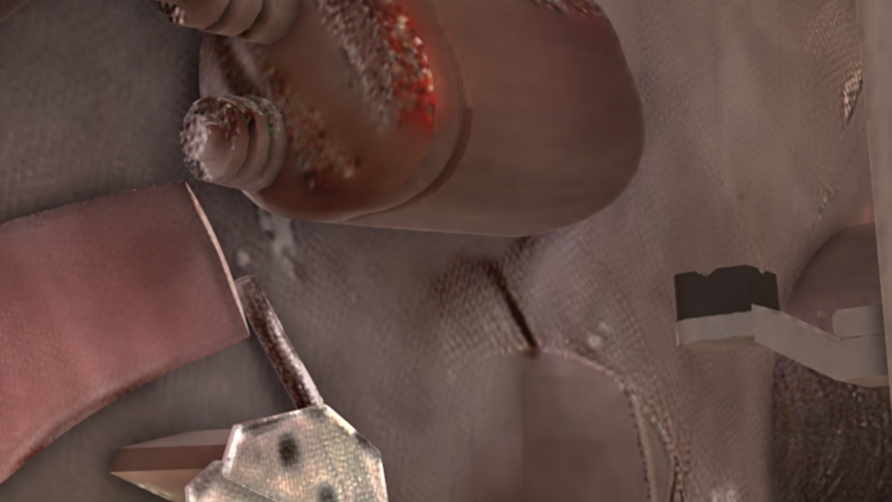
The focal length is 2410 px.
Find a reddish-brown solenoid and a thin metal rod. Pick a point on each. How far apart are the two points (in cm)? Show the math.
Reddish-brown solenoid: at (422, 68), depth ≈ 45.8 cm
Thin metal rod: at (282, 349), depth ≈ 49.3 cm
Offset across the image ≈ 6.3 cm
Depth offset = 49.3 - 45.8 = 3.5 cm
Distance = sqrt(offset across the image^2 + depth offset^2) = sqrt(6.3^2 + 3.5^2) = 7.2 cm
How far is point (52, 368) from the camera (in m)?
0.449
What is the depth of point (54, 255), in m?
0.448
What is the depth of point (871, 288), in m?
0.646
